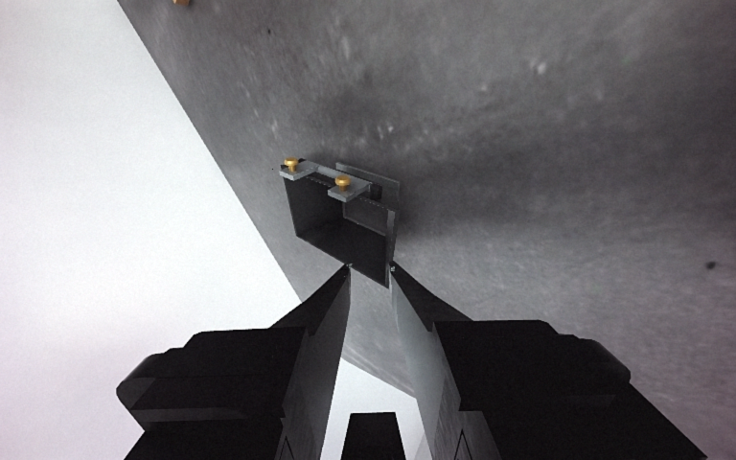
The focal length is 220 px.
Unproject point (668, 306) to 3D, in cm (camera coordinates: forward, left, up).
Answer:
(12.8, -17.5, -4.4)

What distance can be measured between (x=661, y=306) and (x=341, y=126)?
25.1 cm

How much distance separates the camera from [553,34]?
10.3cm

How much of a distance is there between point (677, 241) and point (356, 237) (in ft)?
0.69

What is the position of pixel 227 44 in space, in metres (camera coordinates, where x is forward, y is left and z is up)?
(0.232, 0.148, 0.196)

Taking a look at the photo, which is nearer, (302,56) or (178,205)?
(302,56)

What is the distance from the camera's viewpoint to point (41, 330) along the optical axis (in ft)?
0.93

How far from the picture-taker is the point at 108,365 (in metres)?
0.32

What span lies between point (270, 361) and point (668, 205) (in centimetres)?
18.4

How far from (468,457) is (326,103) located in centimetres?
22.8

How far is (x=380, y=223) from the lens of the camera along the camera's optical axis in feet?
0.76

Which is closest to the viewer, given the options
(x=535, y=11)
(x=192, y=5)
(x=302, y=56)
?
(x=535, y=11)

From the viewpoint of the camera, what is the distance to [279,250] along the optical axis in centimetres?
43.2

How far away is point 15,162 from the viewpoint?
0.27m

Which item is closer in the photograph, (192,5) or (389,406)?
(192,5)

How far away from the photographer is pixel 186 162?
0.40 metres

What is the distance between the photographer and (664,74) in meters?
0.09
